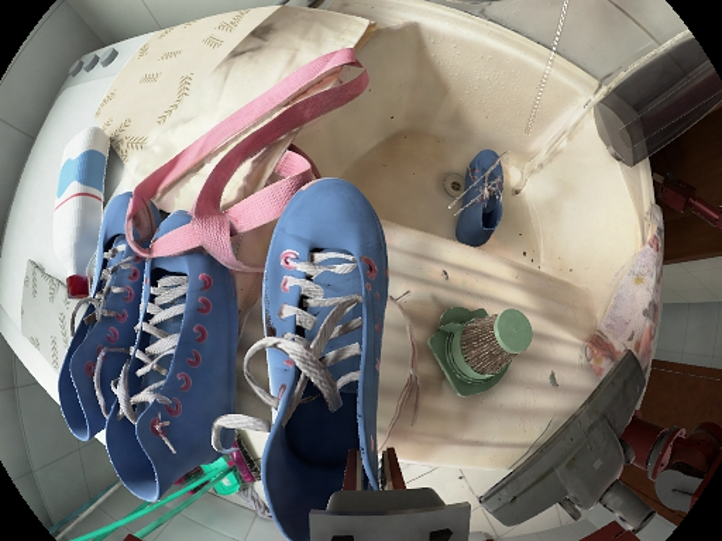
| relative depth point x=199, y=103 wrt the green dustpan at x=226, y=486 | -71.7 centimeters |
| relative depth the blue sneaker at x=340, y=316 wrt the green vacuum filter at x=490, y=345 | -8.4 centimeters |
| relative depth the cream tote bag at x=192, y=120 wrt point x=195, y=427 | 10.2 centimeters |
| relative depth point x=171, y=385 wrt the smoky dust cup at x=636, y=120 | -5.0 centimeters |
